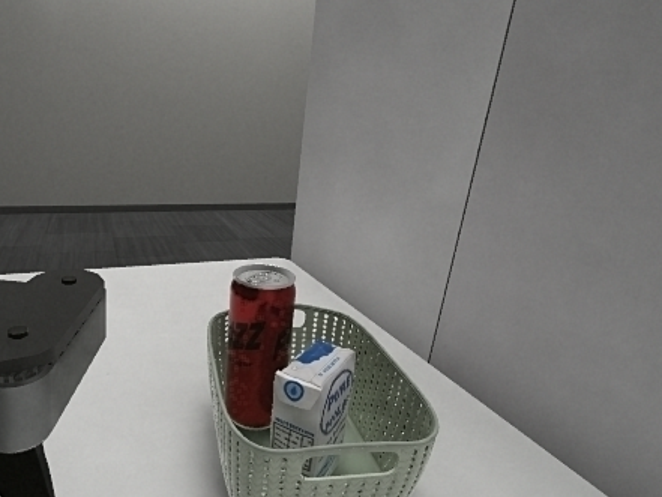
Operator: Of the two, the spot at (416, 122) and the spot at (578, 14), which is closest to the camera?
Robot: The spot at (578, 14), I think.
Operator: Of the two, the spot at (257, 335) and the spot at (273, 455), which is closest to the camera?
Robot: The spot at (273, 455), I think.
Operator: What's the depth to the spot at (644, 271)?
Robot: I'd say 428 mm.
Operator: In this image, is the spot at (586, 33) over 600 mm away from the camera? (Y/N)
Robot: N
